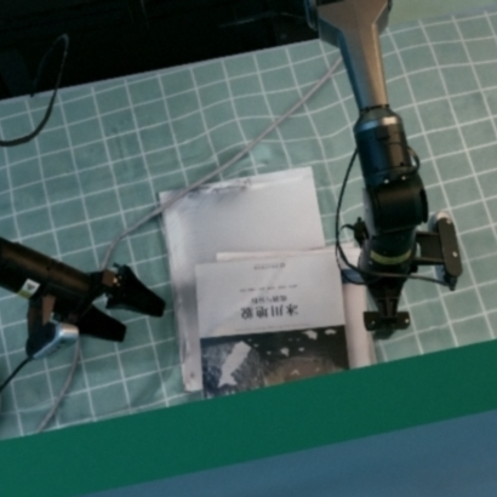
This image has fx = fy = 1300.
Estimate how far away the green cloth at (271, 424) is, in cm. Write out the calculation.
Real size ≈ 5.6 cm
Edge pixels: (264, 386), (278, 454)
Apparent size = sqrt((278 - 264)^2 + (454 - 386)^2) = 69 px
Depth = focal length * real size / apparent size = 1300 * 5.6 / 69 = 105.5 cm
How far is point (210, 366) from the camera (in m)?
1.635
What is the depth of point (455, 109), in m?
1.787
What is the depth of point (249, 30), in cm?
243.4
